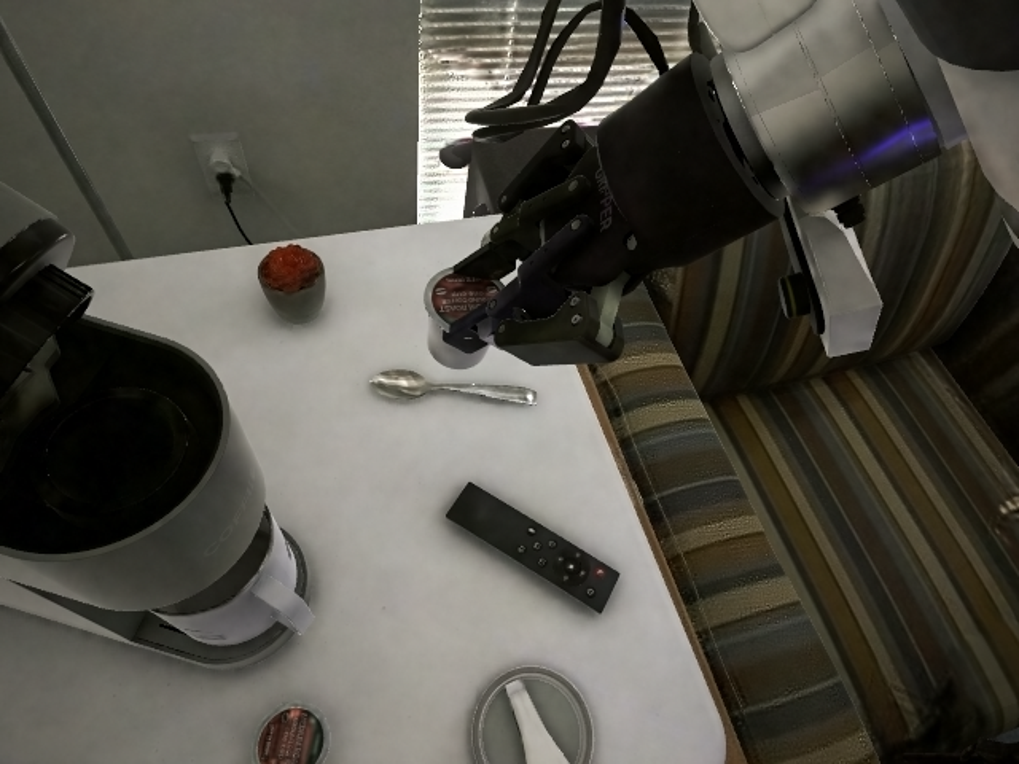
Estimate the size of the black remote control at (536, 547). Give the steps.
Physical size ≈ 15.1 cm
Edge pixels: (457, 498), (611, 594)
Size in pixels = sqrt((611 - 457)^2 + (594 - 498)^2) = 181 px
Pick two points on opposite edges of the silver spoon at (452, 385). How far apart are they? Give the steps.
Physical size ≈ 15.9 cm
Edge pixels: (371, 382), (534, 390)
Size in pixels = sqrt((534 - 371)^2 + (390 - 382)^2) = 163 px
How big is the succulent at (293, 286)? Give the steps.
Physical size ≈ 7.7 cm
Edge pixels: (284, 246), (303, 323)
Size in pixels = sqrt((303 - 284)^2 + (323 - 246)^2) = 79 px
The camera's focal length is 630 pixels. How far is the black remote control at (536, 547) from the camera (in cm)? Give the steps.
Distance = focal length * physical size / size in pixels = 630 * 15.1 / 181 = 52.6 cm
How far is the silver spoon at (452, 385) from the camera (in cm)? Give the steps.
Distance = focal length * physical size / size in pixels = 630 * 15.9 / 163 = 61.5 cm
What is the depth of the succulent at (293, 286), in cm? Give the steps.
Distance = focal length * physical size / size in pixels = 630 * 7.7 / 79 = 61.4 cm
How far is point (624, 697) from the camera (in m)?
0.49
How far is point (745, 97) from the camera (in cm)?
21.4
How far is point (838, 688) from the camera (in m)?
0.57
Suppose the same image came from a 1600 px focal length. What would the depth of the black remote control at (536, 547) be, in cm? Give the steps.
Distance = focal length * physical size / size in pixels = 1600 * 15.1 / 181 = 133.5 cm
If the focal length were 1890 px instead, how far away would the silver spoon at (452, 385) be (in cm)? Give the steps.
Distance = focal length * physical size / size in pixels = 1890 * 15.9 / 163 = 184.4 cm
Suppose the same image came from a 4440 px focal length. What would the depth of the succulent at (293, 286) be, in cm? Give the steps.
Distance = focal length * physical size / size in pixels = 4440 * 7.7 / 79 = 432.8 cm
